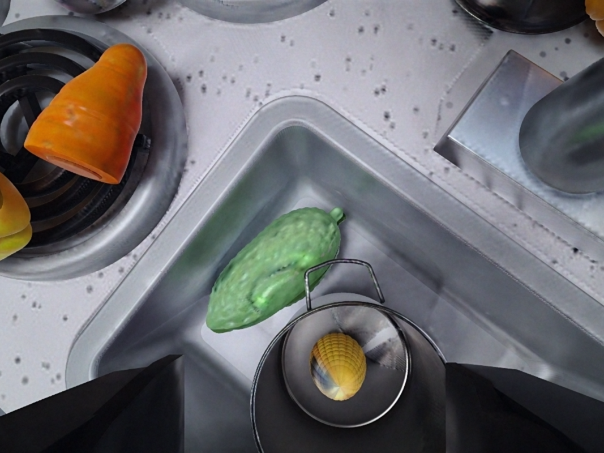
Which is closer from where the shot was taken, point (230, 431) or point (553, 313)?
point (553, 313)

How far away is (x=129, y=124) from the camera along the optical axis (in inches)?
4.84

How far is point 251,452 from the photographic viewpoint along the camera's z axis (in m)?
0.169

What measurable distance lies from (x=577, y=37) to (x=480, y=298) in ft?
0.480

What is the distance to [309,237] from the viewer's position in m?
0.167

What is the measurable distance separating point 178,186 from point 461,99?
0.491ft

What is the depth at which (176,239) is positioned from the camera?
149 mm

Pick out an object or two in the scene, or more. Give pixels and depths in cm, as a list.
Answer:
- yellow corn (343, 353): 17.4 cm
- orange carrot (94, 123): 11.1 cm

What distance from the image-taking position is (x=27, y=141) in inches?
4.24

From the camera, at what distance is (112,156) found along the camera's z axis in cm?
11.8

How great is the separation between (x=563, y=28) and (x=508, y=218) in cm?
10.0

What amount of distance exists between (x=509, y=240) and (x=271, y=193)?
0.132 m

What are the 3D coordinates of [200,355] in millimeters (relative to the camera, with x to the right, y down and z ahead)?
(-69, 88, 207)

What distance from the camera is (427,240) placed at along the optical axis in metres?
0.165

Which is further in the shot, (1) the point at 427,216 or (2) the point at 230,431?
(2) the point at 230,431

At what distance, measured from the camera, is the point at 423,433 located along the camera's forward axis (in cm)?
15.7

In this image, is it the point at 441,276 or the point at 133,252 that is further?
the point at 441,276

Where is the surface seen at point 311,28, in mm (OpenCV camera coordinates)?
(5, -105, 158)
